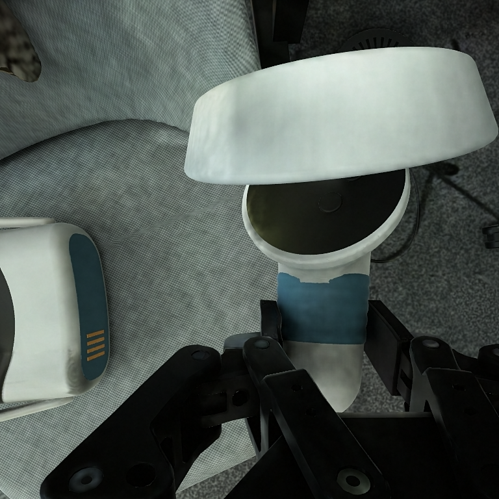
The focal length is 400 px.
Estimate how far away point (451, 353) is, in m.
0.12
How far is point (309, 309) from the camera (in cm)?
14.8
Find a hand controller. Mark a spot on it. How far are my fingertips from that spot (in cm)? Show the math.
Where the fingertips would meet: pixel (319, 321), depth ≈ 17.0 cm
Hand controller: pixel (285, 140), depth ≈ 9.3 cm
Forward = object depth − fingertip depth = 9.3 − 17.0 = -7.7 cm
Right of the fingertips ≈ -2.1 cm
Down from the fingertips ≈ -5.6 cm
Distance = √(forward² + right² + down²) = √((-7.7)² + (-2.1)² + (-5.6)²) = 9.7 cm
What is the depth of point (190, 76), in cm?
39.6
